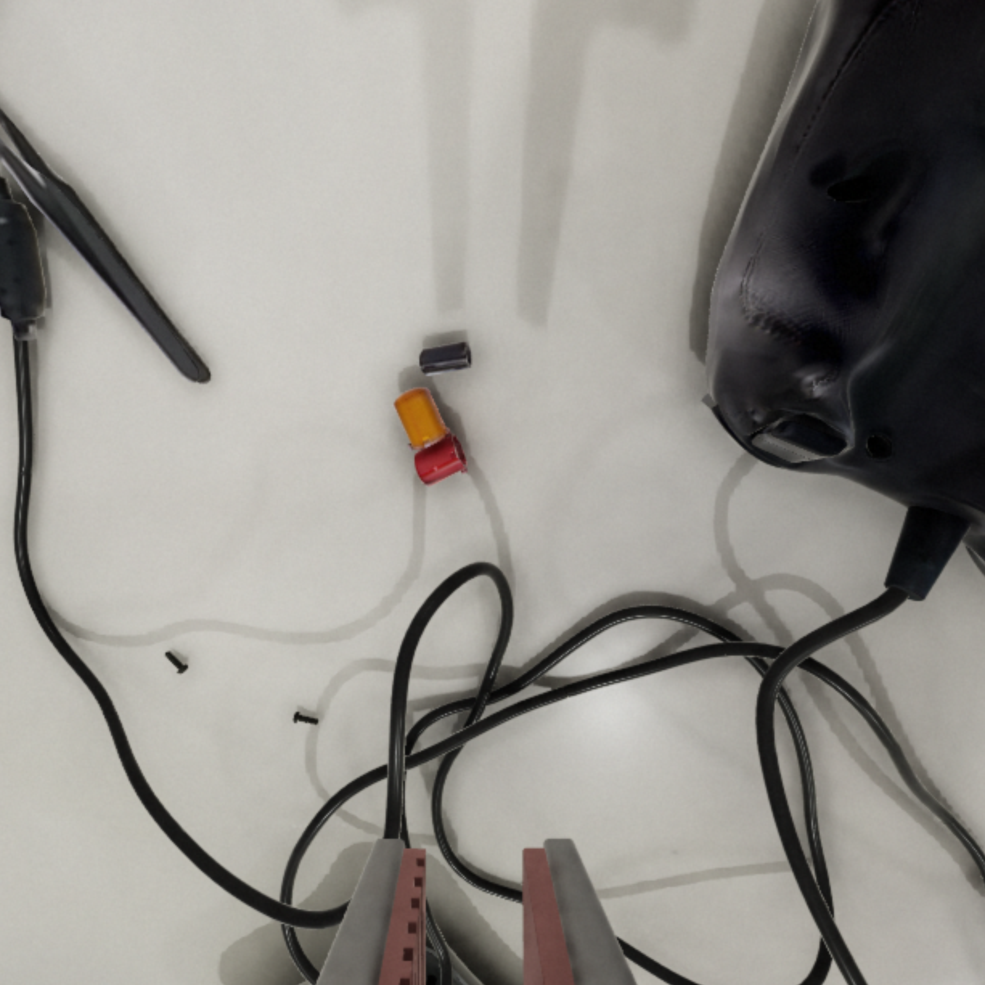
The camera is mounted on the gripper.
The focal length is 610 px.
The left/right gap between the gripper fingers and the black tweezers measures 11.5 centimetres to the left.
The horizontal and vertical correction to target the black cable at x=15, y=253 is 12.7 centimetres to the left and 12.6 centimetres up.
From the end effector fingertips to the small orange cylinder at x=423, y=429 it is 11.0 centimetres.
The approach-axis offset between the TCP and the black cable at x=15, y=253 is 7.9 centimetres.
